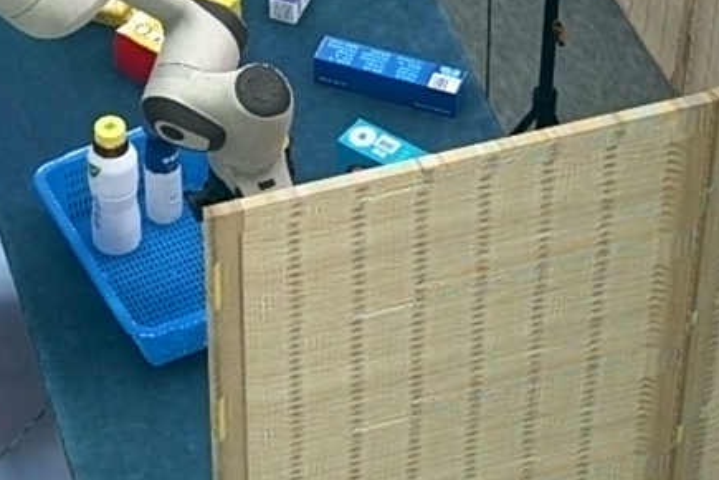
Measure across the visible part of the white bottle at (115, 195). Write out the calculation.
Actual size ≈ 5.6 cm
Endpoints: (92, 197), (135, 195)
Size in the image = sqrt((135 - 92)^2 + (197 - 195)^2) = 43 px
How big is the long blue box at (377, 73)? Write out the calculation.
Actual size ≈ 21.9 cm
Endpoints: (314, 57), (465, 96)
Size in the image = sqrt((465 - 314)^2 + (96 - 57)^2) = 156 px
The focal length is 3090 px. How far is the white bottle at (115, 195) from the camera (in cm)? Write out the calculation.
Distance = focal length * actual size / size in the image = 3090 * 5.6 / 43 = 402.4 cm
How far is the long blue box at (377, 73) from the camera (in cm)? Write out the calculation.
Distance = focal length * actual size / size in the image = 3090 * 21.9 / 156 = 433.8 cm
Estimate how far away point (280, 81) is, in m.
3.674
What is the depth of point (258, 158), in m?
3.735
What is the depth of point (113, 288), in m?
3.964
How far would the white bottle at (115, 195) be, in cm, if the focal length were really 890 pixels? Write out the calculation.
Distance = focal length * actual size / size in the image = 890 * 5.6 / 43 = 115.9 cm
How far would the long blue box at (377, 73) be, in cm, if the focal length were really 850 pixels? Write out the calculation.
Distance = focal length * actual size / size in the image = 850 * 21.9 / 156 = 119.3 cm
